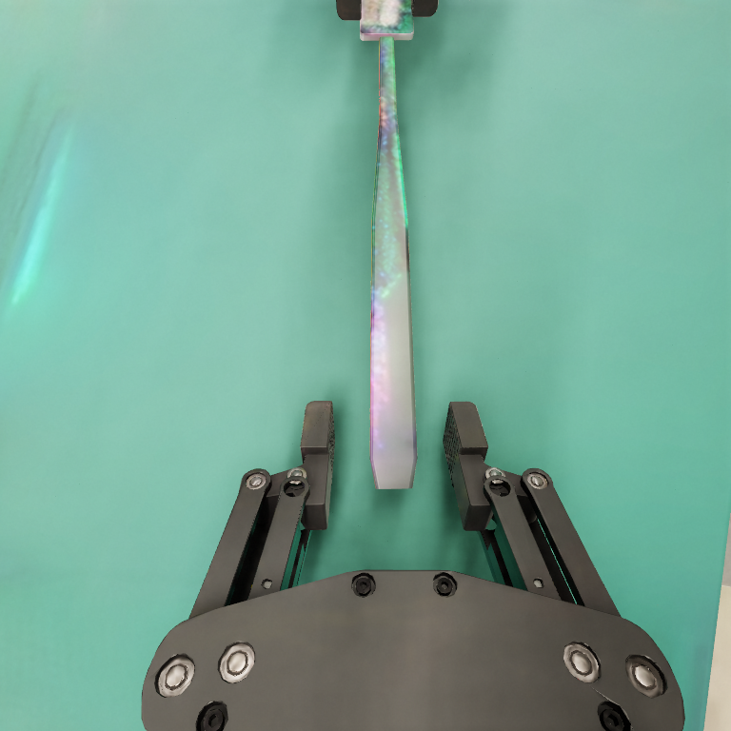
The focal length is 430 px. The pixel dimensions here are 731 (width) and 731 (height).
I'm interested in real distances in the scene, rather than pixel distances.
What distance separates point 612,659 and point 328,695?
5.0cm

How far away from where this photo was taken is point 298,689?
0.234 feet

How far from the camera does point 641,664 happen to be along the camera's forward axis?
0.075 m

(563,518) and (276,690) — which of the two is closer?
(276,690)

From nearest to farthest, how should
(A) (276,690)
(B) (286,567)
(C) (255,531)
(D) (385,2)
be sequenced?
1. (A) (276,690)
2. (B) (286,567)
3. (C) (255,531)
4. (D) (385,2)

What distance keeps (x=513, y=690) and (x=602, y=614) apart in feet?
0.075

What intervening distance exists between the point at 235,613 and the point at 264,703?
0.016 meters

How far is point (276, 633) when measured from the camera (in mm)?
78

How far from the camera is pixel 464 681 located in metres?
0.072

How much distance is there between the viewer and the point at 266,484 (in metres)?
0.107

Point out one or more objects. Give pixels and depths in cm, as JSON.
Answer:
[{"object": "long thin flat bar", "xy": [391, 438], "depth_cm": 11.7}]

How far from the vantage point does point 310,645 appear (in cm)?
7.6

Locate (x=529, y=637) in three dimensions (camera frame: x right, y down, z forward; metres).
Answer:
(0.030, 0.049, 0.077)

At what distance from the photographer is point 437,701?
2.76 inches

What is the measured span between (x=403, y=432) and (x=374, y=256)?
5.2 cm

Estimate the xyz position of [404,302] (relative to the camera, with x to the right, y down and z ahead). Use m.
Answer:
(0.011, -0.018, 0.123)

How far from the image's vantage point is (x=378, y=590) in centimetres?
8.4
